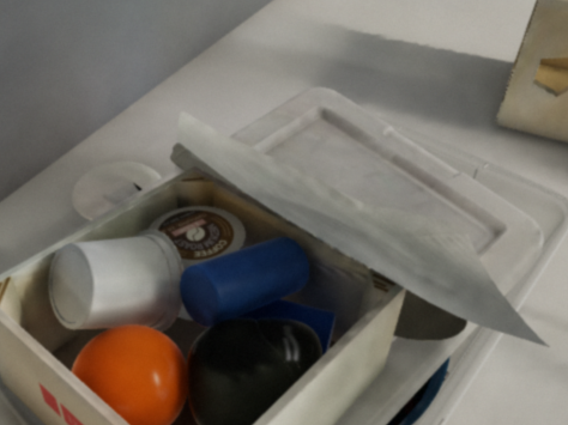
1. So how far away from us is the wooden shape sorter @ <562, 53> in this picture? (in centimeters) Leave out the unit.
56.9
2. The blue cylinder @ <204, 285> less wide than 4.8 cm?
yes
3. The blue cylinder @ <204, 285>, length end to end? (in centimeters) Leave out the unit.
6.3
